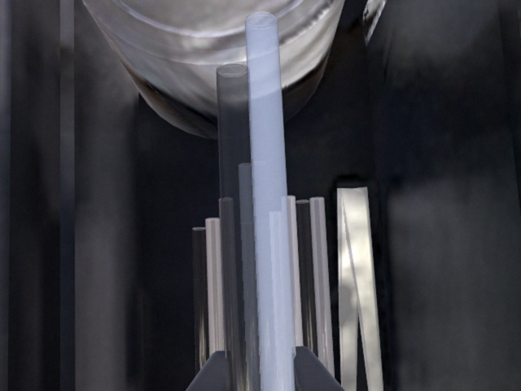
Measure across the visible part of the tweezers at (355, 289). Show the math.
Physical size ≈ 1.5 cm
Edges: (338, 290), (375, 288)
Size in pixels = √((375 − 338)² + (290 − 288)²) = 37 px
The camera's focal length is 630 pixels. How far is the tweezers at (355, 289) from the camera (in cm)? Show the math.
Distance from the camera = focal length × physical size ÷ size in pixels = 630 × 1.5 ÷ 37 = 25.5 cm
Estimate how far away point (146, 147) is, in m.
0.277
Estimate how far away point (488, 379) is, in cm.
14.7
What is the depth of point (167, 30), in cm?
17.9
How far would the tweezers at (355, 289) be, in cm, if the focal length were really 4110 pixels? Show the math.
Distance from the camera = focal length × physical size ÷ size in pixels = 4110 × 1.5 ÷ 37 = 166.6 cm
